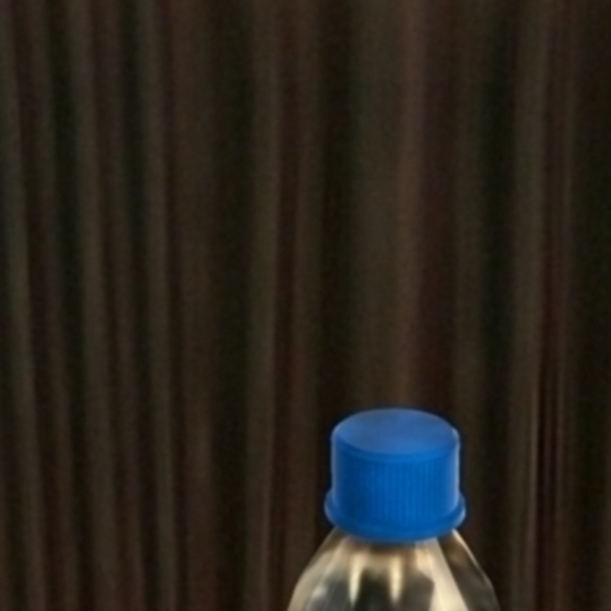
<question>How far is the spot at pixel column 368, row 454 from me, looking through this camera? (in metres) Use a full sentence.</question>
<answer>The z-distance from the camera to the spot at pixel column 368, row 454 is 0.330 metres.</answer>
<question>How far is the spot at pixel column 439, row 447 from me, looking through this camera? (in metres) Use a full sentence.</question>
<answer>The z-distance from the camera to the spot at pixel column 439, row 447 is 0.333 metres.</answer>
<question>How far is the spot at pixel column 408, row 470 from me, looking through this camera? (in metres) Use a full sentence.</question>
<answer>The z-distance from the camera to the spot at pixel column 408, row 470 is 0.329 metres.</answer>
